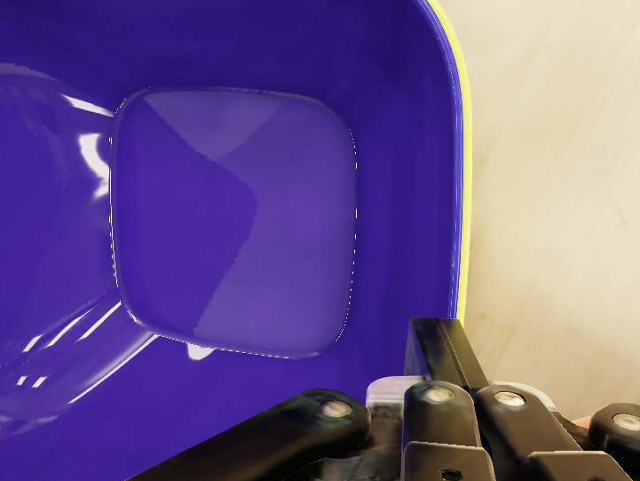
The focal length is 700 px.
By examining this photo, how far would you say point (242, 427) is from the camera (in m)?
0.108

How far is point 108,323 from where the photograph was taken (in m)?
0.296

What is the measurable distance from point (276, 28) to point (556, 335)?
0.149 metres

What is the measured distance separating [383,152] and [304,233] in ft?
0.167

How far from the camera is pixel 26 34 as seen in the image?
0.800 ft

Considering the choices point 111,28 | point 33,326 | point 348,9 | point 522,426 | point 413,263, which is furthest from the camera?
point 33,326

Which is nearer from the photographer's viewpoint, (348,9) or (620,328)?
(348,9)

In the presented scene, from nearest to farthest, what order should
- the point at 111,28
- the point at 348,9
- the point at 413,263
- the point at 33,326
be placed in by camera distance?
the point at 348,9 → the point at 413,263 → the point at 111,28 → the point at 33,326

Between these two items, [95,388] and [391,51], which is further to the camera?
[95,388]

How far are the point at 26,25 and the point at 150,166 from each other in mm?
69

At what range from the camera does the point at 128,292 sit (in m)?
0.299

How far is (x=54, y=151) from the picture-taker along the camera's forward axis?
272mm

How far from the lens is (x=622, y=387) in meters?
0.257

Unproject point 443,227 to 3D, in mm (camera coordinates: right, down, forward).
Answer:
(33, -4, 188)

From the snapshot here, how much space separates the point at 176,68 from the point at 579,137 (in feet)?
0.479

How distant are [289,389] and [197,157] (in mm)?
98

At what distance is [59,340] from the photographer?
0.941 feet

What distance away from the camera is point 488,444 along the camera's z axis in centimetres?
12.0

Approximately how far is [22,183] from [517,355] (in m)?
0.201

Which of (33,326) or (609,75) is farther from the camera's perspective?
(33,326)

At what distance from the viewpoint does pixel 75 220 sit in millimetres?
284

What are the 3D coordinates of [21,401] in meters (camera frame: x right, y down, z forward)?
(-0.117, 0.063, 0.274)

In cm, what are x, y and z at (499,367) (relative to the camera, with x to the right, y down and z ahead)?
(6.9, 4.9, 27.1)
